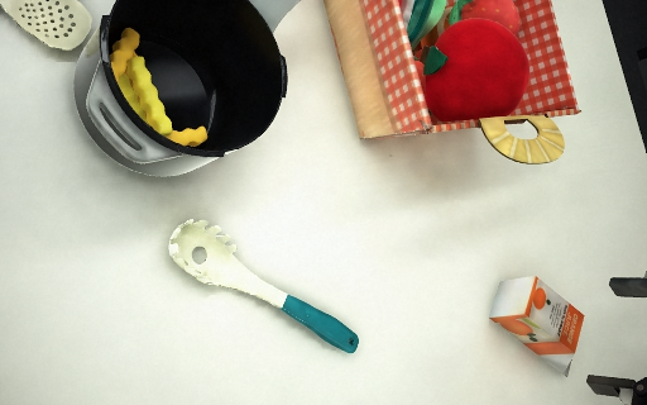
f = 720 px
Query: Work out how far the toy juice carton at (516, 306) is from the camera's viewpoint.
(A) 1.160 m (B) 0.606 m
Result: (B)
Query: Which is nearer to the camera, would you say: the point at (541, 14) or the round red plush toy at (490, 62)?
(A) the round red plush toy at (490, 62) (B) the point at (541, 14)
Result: (A)
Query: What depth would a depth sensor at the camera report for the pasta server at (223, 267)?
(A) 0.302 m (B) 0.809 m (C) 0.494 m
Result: (C)
